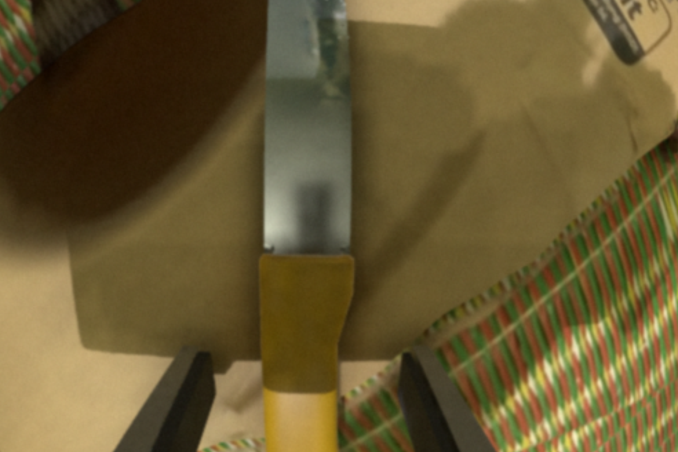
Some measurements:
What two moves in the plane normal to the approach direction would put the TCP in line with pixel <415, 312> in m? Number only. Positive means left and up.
(-0.027, +0.012)
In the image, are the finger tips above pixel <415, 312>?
no
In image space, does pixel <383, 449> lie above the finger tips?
no
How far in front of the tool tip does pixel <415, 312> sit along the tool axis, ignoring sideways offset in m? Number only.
0.008
